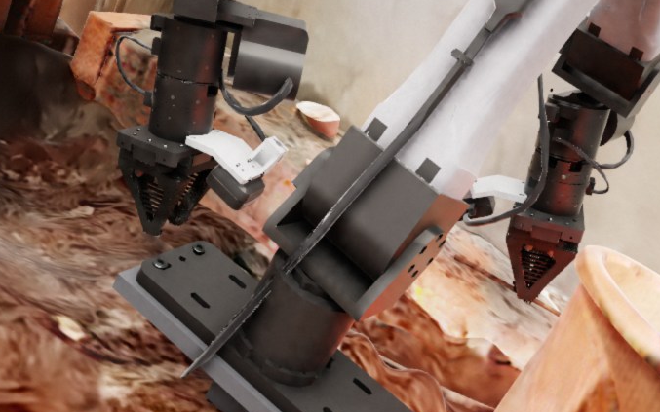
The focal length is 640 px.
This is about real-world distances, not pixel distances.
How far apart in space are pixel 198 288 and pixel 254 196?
176mm

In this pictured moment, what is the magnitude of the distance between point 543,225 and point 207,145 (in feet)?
1.032

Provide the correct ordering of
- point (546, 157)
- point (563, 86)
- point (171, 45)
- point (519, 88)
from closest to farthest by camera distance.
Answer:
point (519, 88) < point (546, 157) < point (171, 45) < point (563, 86)

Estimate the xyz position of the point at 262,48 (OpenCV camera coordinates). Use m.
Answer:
(-0.059, -0.138, 0.560)

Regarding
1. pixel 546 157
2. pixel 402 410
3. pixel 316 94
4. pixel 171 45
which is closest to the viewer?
pixel 402 410

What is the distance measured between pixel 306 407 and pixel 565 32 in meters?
0.257

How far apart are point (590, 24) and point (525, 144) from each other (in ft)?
0.774

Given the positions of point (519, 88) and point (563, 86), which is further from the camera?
point (563, 86)

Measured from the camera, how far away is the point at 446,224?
0.375 m

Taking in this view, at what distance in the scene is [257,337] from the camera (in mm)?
375

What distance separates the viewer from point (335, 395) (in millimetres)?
389

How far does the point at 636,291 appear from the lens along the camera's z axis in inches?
21.47

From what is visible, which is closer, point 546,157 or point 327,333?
point 327,333

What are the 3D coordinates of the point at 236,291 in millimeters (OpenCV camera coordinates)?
(-63, 58, 429)

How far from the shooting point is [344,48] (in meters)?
0.827

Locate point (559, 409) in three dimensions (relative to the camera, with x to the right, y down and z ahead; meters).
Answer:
(0.154, 0.137, 0.424)

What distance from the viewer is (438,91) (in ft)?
1.094

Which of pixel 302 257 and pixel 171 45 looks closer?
pixel 302 257

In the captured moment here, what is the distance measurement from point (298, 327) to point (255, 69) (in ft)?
0.913

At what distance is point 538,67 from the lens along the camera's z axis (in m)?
0.351

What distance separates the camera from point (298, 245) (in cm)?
36.1

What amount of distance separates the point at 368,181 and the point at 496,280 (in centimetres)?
37.8

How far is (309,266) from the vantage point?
36.3cm
